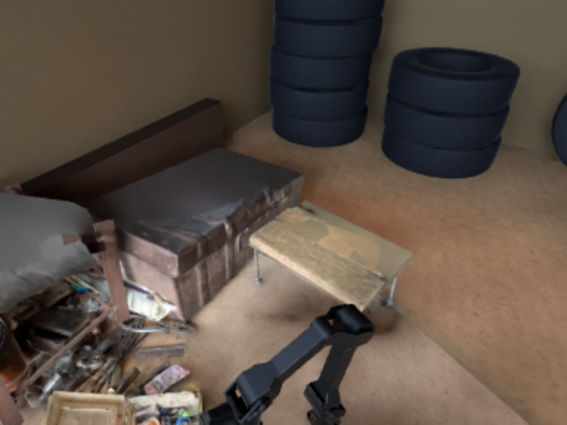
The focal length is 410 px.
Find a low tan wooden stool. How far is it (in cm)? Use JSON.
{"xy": [343, 276], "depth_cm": 120.1}
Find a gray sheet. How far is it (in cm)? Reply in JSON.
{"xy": [21, 256], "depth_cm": 107.0}
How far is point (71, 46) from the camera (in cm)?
150.2
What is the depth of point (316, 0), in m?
1.943
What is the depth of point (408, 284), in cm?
148.1
